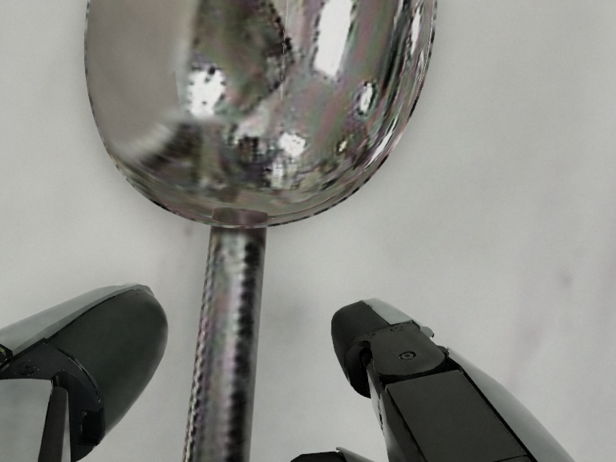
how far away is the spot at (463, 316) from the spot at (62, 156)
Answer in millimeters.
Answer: 163
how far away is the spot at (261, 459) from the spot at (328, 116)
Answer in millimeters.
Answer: 133
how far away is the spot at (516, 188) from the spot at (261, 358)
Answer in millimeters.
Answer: 113
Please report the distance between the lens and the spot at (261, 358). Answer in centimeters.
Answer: 24.3
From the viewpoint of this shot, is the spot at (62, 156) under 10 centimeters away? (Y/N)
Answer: N
